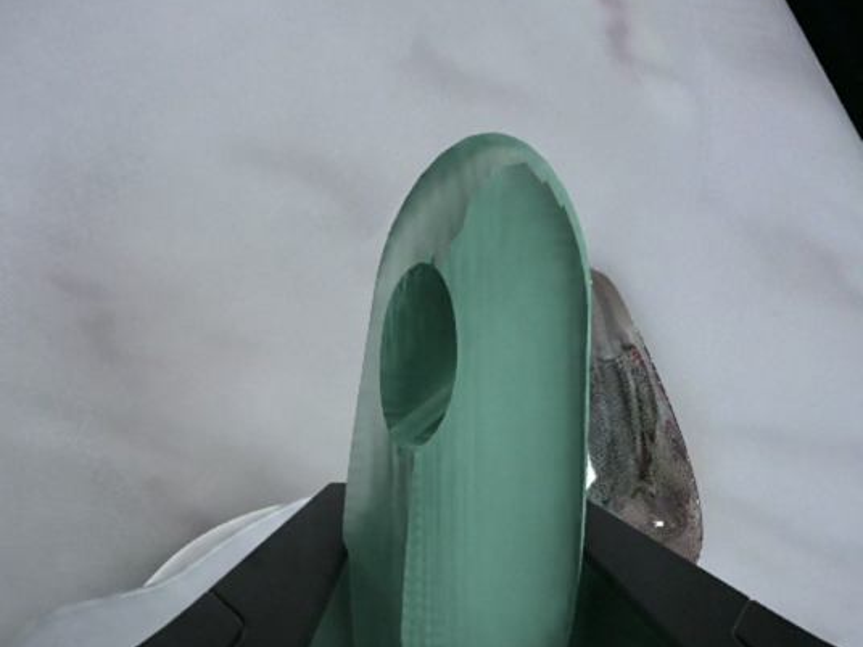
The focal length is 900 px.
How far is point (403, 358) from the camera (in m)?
0.073
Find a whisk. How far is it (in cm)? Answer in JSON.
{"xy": [472, 544], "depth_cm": 7.4}
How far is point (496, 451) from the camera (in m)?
0.069
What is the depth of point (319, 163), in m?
0.406
